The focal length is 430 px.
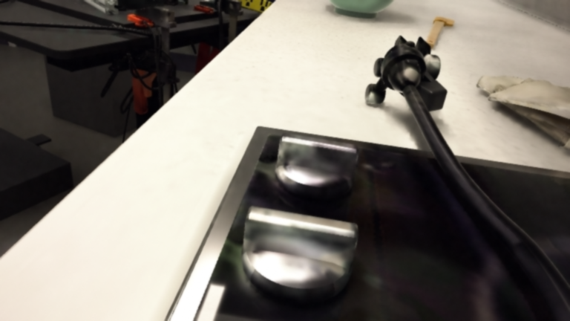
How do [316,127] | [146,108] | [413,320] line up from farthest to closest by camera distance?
[146,108]
[316,127]
[413,320]

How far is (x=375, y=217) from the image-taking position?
8.23 inches

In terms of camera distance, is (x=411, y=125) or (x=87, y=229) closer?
(x=87, y=229)

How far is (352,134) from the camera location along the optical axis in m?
0.306

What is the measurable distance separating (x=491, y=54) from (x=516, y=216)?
1.481 ft

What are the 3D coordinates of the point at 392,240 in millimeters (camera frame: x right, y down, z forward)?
(49, 36, 194)

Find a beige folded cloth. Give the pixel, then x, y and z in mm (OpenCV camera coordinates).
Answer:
(553, 112), at (206, -37, 329)

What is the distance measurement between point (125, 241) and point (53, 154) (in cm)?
171.4

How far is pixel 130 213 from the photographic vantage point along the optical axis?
7.78 inches

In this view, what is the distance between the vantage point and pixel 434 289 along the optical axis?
16.9 cm

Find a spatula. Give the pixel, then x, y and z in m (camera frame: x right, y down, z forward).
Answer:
(432, 34), at (0.221, -0.189, 0.644)

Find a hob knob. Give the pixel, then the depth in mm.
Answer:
(296, 162), 225 mm

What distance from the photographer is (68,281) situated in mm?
158

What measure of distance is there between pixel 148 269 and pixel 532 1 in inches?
49.55

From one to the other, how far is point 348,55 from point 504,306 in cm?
38.6

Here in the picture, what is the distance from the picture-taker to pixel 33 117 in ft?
7.192

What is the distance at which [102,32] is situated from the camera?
769 mm

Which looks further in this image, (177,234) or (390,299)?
(177,234)

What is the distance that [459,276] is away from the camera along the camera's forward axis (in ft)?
0.584

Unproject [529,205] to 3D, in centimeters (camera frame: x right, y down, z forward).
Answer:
(13.4, 2.5, 23.5)
